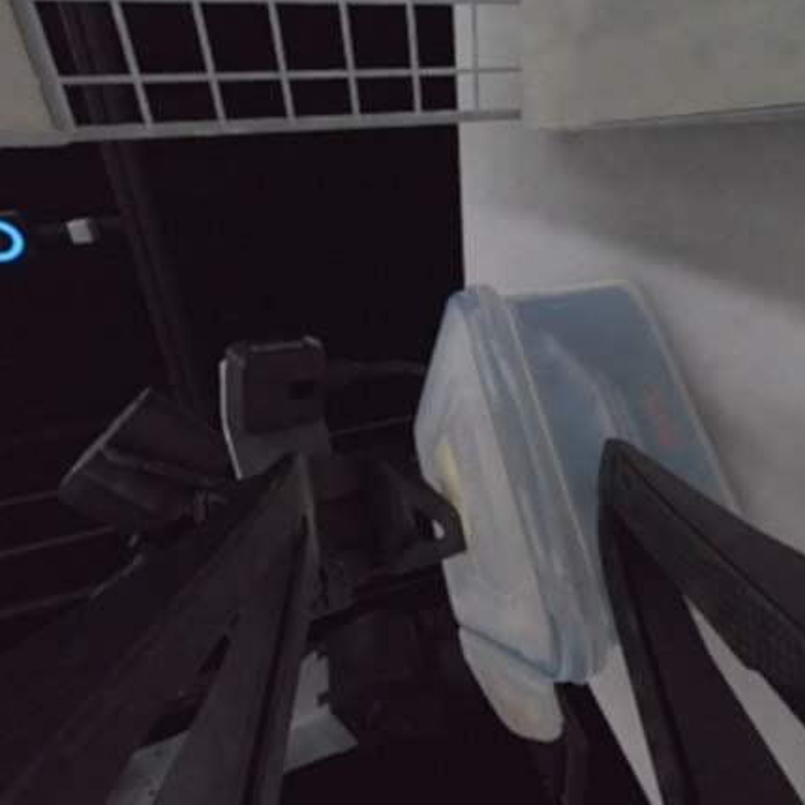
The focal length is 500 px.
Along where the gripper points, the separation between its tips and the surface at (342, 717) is 10.5 centimetres.
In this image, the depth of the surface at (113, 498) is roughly 28.5 centimetres.
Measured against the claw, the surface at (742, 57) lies right.
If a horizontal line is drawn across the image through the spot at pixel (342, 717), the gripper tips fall above it.
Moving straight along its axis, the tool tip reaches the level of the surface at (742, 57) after 5.1 centimetres.
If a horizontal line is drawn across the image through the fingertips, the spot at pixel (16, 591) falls below it.
